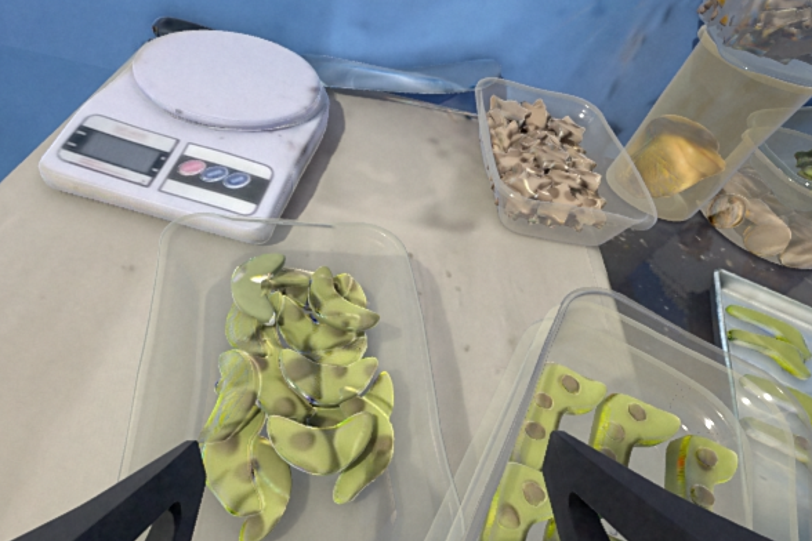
- After going 3.9 centimetres forward, am I still short of the spotted green boot-shaped slab at (620, 436)?
A) Yes B) No
- A)
- The white kitchen scale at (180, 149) — how much sideways and how much up or down to line up?
A) left by 13.4 centimetres, then up by 5.2 centimetres B) left by 13.4 centimetres, then down by 5.2 centimetres C) right by 13.4 centimetres, then up by 5.2 centimetres D) right by 13.4 centimetres, then down by 5.2 centimetres
- A)
- The spotted green boot-shaped slab at (620, 436) is on the left or the right of the end effector?
A) left B) right
- B)
